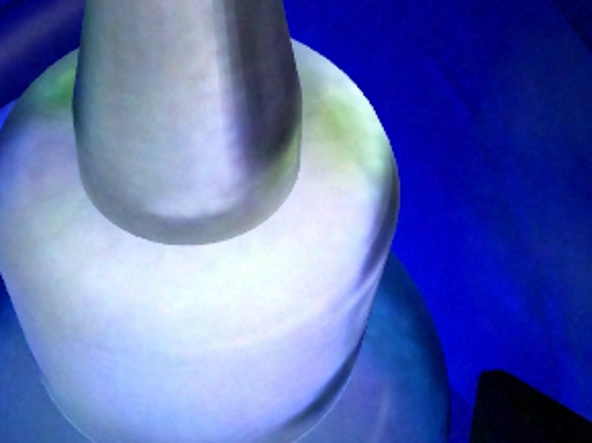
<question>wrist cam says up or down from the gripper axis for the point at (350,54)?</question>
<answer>up</answer>
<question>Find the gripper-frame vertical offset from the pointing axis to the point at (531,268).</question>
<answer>1.8 centimetres up</answer>
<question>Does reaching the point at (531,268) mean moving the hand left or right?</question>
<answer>right</answer>
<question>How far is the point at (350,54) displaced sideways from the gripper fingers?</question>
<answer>2.0 centimetres to the right</answer>
